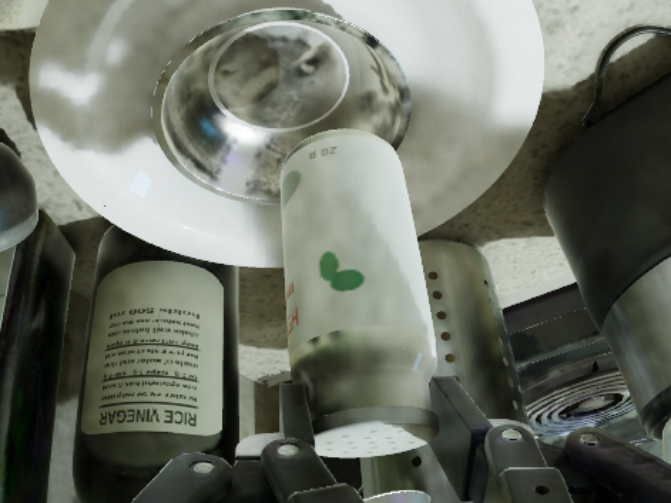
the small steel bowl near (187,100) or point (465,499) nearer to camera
point (465,499)
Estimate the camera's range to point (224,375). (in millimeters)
300 mm
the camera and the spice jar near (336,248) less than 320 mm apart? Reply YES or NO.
YES
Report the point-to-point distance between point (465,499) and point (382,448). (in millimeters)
37 mm
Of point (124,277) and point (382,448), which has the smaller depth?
point (382,448)
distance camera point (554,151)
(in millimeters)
333 mm
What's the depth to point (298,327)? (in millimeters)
165 mm
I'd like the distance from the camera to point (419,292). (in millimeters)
170 mm
